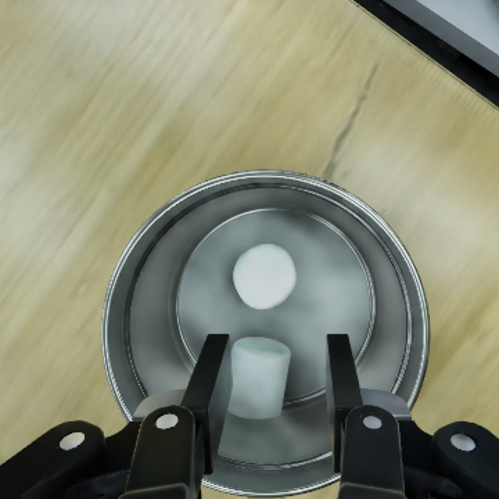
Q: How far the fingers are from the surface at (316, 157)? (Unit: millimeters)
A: 125mm
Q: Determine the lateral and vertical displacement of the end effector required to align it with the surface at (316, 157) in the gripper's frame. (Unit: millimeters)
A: right by 18mm, up by 59mm
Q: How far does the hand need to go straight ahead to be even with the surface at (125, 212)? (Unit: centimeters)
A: 10.0cm
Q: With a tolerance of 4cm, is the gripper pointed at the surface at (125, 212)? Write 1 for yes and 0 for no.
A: 0
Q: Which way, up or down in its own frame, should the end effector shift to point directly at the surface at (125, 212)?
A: up
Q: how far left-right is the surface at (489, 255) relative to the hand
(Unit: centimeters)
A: right by 11.5cm
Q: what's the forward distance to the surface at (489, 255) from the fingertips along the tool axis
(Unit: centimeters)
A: 9.3cm
